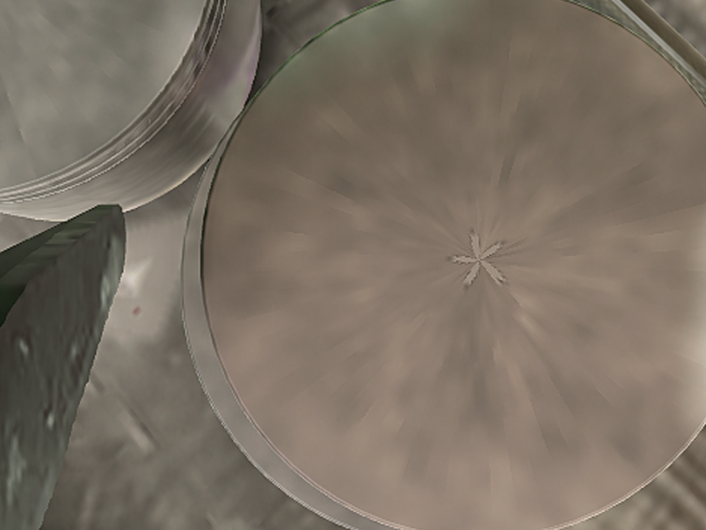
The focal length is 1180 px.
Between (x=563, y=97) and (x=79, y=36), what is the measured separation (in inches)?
3.21

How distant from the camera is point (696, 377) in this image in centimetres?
11.8

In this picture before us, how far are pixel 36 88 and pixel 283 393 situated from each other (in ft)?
0.246

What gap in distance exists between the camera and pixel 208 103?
0.200m

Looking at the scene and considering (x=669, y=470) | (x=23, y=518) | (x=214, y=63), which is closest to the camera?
(x=23, y=518)

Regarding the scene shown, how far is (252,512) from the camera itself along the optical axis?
0.232 m

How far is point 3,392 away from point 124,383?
14.3 cm

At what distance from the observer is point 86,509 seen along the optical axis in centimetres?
23.3

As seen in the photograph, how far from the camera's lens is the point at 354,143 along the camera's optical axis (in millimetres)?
119

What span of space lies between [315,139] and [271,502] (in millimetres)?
128

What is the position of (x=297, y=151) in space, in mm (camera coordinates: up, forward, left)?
(11, 119, 6)

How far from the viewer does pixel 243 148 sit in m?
0.119

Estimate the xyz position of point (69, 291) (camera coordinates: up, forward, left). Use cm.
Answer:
(-0.2, 11.1, 2.6)

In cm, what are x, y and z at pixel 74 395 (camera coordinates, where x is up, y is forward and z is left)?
(-1.2, 11.3, 2.6)

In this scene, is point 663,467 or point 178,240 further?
point 178,240

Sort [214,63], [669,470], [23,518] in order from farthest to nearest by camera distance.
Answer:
1. [669,470]
2. [214,63]
3. [23,518]

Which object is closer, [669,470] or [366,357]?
[366,357]

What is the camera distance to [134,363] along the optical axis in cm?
23.3

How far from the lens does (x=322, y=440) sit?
11.9cm

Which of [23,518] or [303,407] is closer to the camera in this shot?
[23,518]

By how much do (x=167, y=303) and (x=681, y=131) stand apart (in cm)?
13.6

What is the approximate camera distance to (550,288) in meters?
0.118

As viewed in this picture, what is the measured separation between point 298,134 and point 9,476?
0.045m
